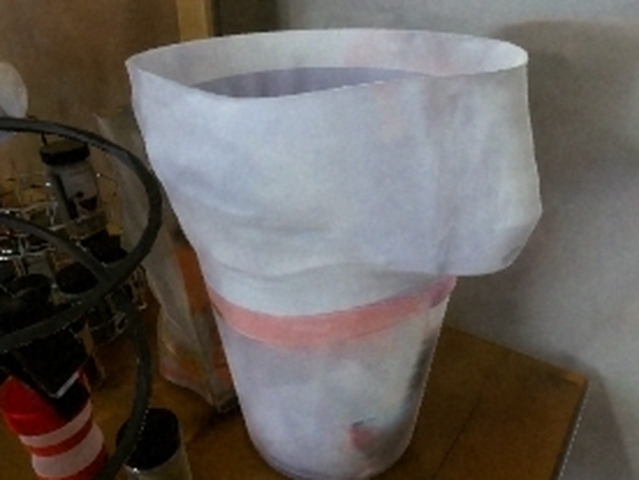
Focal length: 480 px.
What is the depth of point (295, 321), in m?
0.289
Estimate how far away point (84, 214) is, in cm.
49.0
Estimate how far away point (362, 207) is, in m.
0.233
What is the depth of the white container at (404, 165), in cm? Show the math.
Physical size ~ 18.5 cm
Opposite edges: (169, 201), (534, 164)
Size in pixels = sqrt((534 - 169)**2 + (201 - 164)**2) = 367 px
Distance = focal length * physical size / size in pixels = 480 * 18.5 / 367 = 24.2 cm
